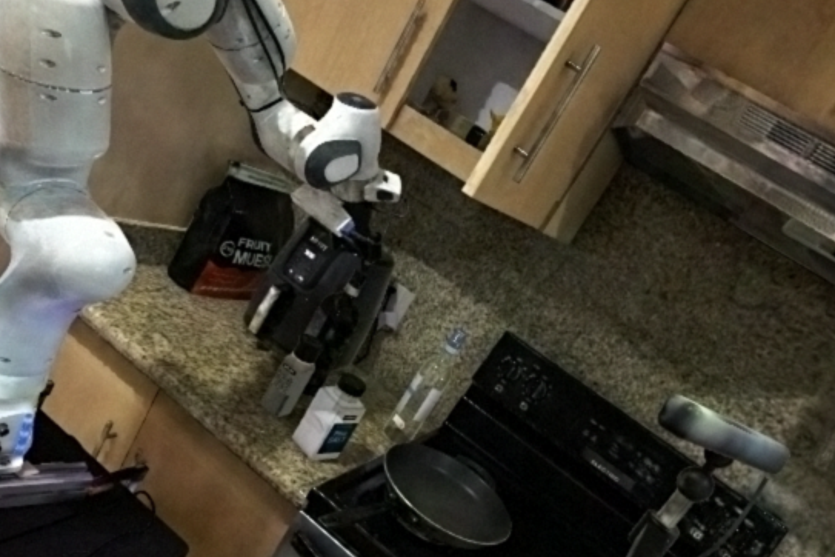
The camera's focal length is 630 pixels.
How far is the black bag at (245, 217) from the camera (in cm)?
160.0
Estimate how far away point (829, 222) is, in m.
0.94
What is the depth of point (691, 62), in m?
1.11
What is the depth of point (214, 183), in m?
1.59
